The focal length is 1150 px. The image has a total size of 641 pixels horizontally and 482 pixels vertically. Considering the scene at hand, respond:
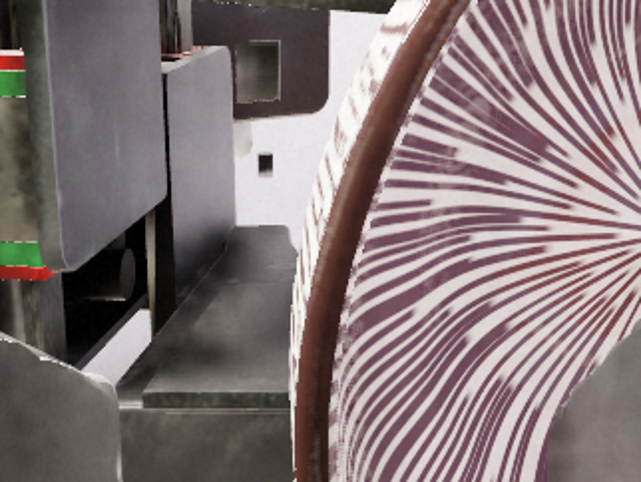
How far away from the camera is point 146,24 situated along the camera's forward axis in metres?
0.19

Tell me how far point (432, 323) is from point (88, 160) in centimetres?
6.4

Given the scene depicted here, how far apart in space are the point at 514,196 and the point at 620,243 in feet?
0.05

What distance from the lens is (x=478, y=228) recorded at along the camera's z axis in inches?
4.98

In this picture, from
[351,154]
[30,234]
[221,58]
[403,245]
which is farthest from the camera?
[221,58]

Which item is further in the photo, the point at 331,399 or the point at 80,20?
the point at 80,20

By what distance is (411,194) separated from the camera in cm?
11.2

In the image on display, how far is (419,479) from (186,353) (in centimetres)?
6.2

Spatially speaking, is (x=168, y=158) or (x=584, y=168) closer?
(x=584, y=168)

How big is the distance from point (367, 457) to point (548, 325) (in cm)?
3.5

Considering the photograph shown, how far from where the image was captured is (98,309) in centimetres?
22.1

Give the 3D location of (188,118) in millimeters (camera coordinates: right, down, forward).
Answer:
(-24, -22, 213)

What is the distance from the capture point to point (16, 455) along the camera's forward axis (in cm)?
7.1

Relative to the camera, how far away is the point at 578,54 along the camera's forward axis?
4.87 inches

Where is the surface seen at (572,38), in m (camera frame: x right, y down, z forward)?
(0.027, -0.022, 0.122)

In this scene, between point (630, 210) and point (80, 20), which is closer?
point (630, 210)

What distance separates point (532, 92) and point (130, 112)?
78mm

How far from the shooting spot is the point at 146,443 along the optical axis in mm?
160

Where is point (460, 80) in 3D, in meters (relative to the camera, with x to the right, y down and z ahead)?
(0.013, -0.015, 0.110)

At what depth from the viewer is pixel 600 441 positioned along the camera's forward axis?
0.241 ft

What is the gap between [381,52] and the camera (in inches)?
3.27

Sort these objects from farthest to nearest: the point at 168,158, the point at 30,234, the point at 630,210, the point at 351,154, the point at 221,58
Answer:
the point at 221,58 → the point at 168,158 → the point at 30,234 → the point at 630,210 → the point at 351,154

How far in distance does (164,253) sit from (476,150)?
97 mm
